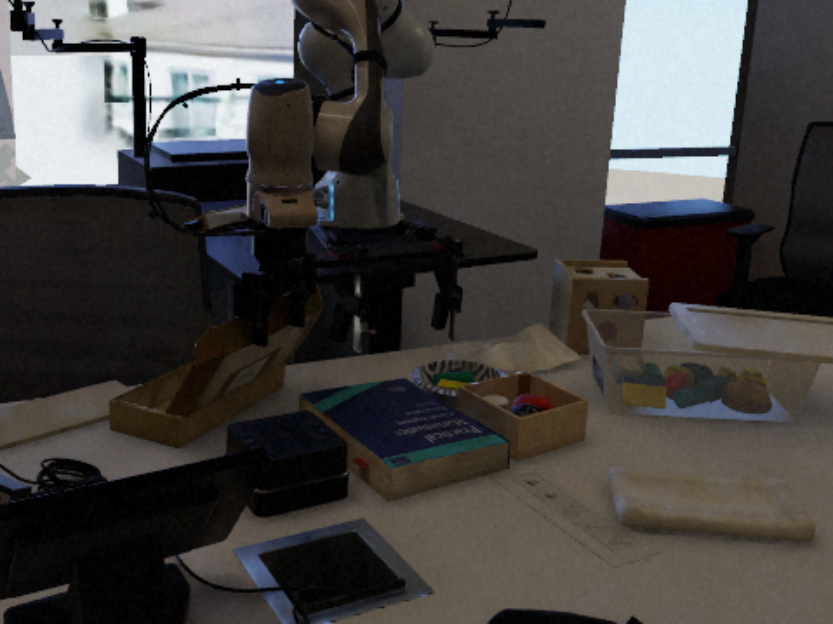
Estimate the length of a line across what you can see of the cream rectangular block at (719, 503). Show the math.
Actual size: about 22.4 cm
Opposite edges: (612, 495), (803, 511)
Apparent size = sqrt((803 - 612)^2 + (511 - 495)^2) = 192 px
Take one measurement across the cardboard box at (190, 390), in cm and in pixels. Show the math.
Actual size: about 33.5 cm
Opposite edges: (120, 432), (319, 315)
Apparent size = sqrt((319 - 120)^2 + (432 - 315)^2) = 231 px
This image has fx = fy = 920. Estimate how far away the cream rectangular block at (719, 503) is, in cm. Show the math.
Depth = focal length * actual size / apparent size = 920 * 22.4 / 192 = 107.3 cm
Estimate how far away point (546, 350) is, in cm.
158.6
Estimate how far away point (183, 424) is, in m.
1.23
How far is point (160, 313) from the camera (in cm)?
166.6
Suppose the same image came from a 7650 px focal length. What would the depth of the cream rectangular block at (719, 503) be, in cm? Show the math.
Depth = focal length * actual size / apparent size = 7650 * 22.4 / 192 = 892.5 cm
